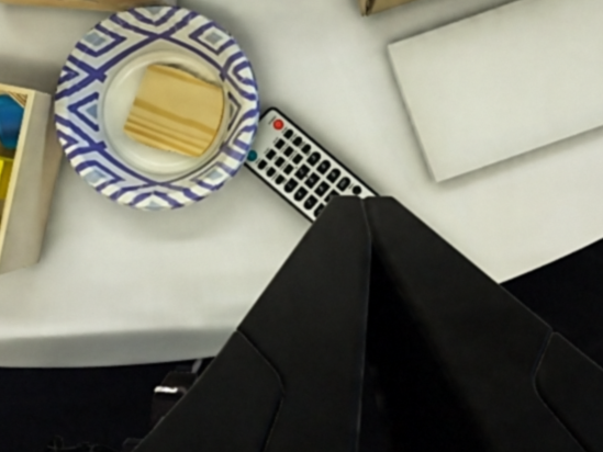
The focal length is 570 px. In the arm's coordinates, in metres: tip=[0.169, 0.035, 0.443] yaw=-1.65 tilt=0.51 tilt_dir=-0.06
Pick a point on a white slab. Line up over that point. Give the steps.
White slab: at (591, 53)
Where the gripper would land: (323, 186)
Error right in the image ≈ 0.207 m
Error up in the image ≈ 0.104 m
Image right, in the arm's axes = (cos(yaw), sin(yaw)) = (cos(-1.65), sin(-1.65)) = (-0.079, -0.997)
Image up, in the arm's axes = (-sin(yaw), cos(yaw)) = (0.997, -0.079)
Move = error right × image right + error up × image up = 0.207 × (-0.079, -0.997) + 0.104 × (0.997, -0.079) = (0.087, -0.215) m
New position = tip + move = (0.169, 0.035) + (0.087, -0.215) = (0.256, -0.180) m
Distance to move = √(0.087² + (-0.215)²) = 0.232 m
Lined up before moving (within 0.02 m)? 0.232 ≥ 0.02, so no
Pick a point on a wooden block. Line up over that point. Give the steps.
Wooden block: at (167, 101)
Where the gripper would land: (323, 186)
Error right in the image ≈ -0.122 m
Error up in the image ≈ 0.066 m
Image right, in the arm's axes = (cos(yaw), sin(yaw)) = (cos(-1.65), sin(-1.65)) = (-0.079, -0.997)
Image up, in the arm's axes = (-sin(yaw), cos(yaw)) = (0.997, -0.079)
Move = error right × image right + error up × image up = -0.122 × (-0.079, -0.997) + 0.066 × (0.997, -0.079) = (0.075, 0.116) m
New position = tip + move = (0.169, 0.035) + (0.075, 0.116) = (0.244, 0.151) m
Distance to move = √(0.075² + 0.116²) = 0.138 m
Lined up before moving (within 0.02 m)? 0.138 ≥ 0.02, so no
